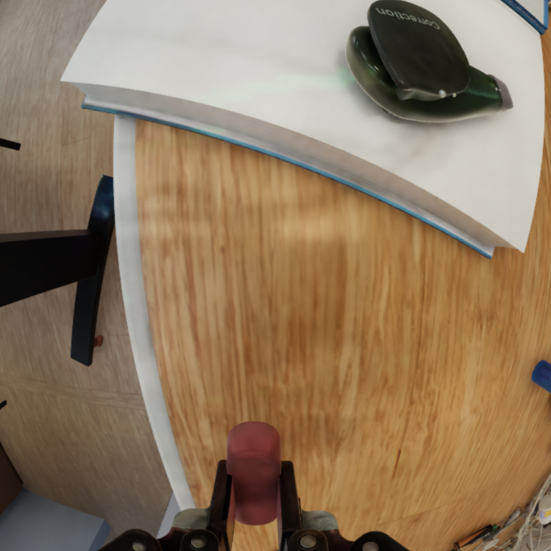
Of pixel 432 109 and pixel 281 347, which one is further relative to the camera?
pixel 281 347

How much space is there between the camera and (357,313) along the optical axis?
135 mm

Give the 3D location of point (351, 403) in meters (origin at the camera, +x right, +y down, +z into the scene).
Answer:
(0.041, 0.069, 0.143)

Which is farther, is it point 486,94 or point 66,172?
point 66,172

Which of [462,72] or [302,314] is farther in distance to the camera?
[302,314]

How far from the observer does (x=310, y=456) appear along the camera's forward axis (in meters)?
0.15

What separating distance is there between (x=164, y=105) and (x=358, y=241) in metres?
0.11

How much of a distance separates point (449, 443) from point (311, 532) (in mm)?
143

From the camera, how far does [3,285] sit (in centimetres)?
37.6

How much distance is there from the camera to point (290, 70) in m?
0.09

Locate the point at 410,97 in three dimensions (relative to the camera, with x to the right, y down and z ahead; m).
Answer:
(0.044, -0.057, 0.074)

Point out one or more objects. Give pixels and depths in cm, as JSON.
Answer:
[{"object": "dark green correction tape", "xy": [398, 79], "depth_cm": 6.4}]

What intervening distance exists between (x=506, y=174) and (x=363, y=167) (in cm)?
6.8

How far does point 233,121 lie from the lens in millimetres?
107

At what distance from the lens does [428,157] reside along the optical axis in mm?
94

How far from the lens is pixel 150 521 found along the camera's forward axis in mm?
1075

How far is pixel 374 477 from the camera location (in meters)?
0.15

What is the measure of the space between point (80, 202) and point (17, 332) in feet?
2.21
